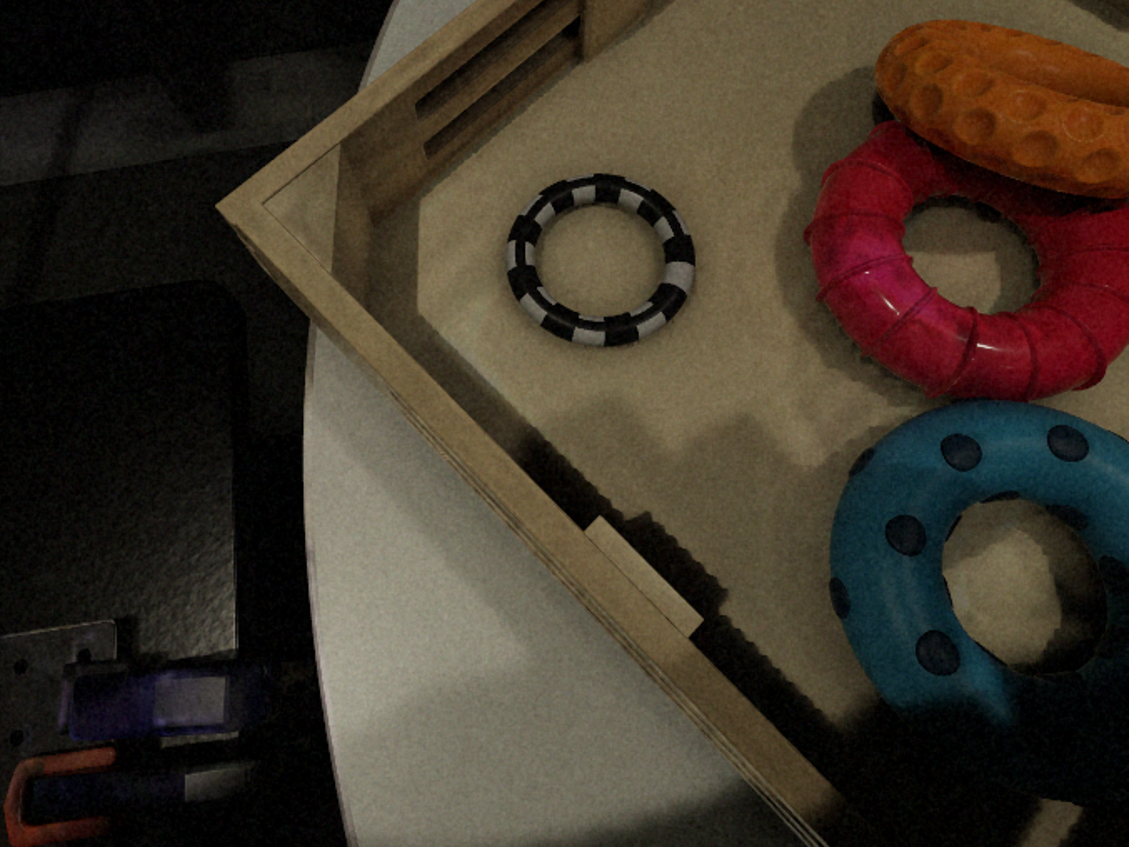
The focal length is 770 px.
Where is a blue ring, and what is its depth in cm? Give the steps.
Position in the image: (901, 614)
Opposite edges: (978, 397), (978, 776)
Size in pixels = 776 - 397 = 379 px
Actual size ≈ 9.2 cm
Depth = focal length × actual size / size in pixels = 770 × 9.2 / 379 = 18.7 cm
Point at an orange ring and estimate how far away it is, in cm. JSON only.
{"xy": [1043, 137], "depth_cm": 20.0}
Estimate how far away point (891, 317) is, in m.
0.216
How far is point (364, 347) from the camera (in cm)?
19.1
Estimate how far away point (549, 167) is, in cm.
26.8
